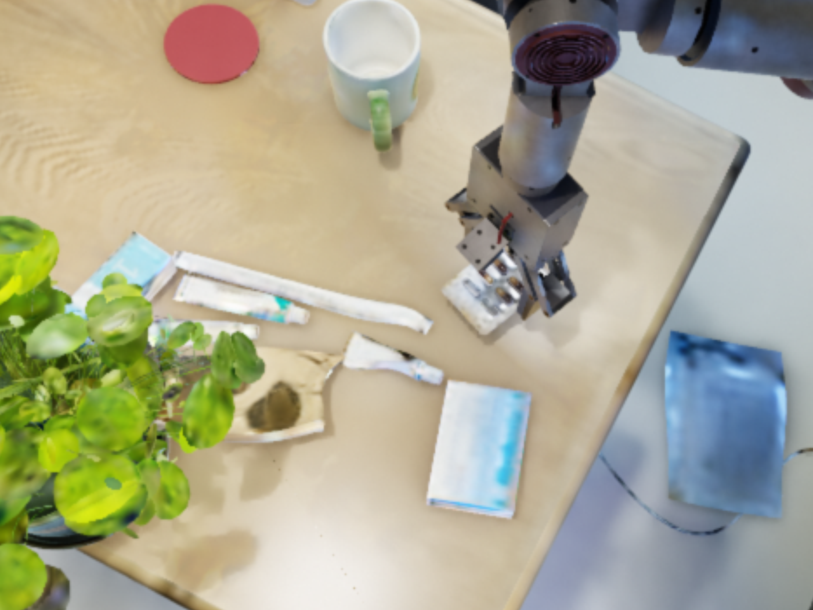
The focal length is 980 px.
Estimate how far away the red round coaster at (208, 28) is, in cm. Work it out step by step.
Real size ≈ 9.0 cm
Edges: (163, 43), (259, 43)
Apparent size = 259 - 163 = 96 px
Distance = focal length × real size / apparent size = 980 × 9.0 / 96 = 91.9 cm
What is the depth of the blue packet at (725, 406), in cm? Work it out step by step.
Real size ≈ 28.6 cm
Edges: (725, 342), (725, 510)
Apparent size = 510 - 342 = 168 px
Distance = focal length × real size / apparent size = 980 × 28.6 / 168 = 166.8 cm
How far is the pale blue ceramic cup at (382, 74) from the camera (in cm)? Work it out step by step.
Real size ≈ 8.1 cm
Edges: (329, 74), (419, 74)
Apparent size = 419 - 329 = 90 px
Distance = focal length × real size / apparent size = 980 × 8.1 / 90 = 88.2 cm
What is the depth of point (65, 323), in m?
0.637
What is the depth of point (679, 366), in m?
1.660
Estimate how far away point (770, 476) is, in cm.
161.5
